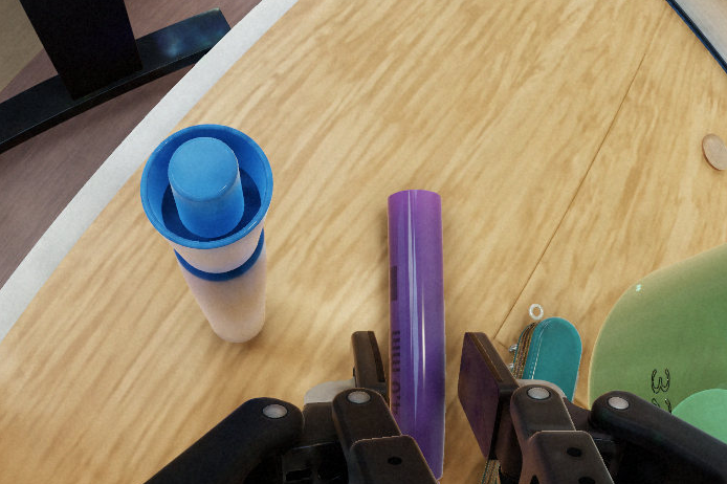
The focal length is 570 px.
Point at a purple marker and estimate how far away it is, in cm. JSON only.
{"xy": [416, 403], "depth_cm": 16.7}
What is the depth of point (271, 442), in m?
0.108
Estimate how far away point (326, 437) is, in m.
0.118
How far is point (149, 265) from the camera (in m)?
0.184
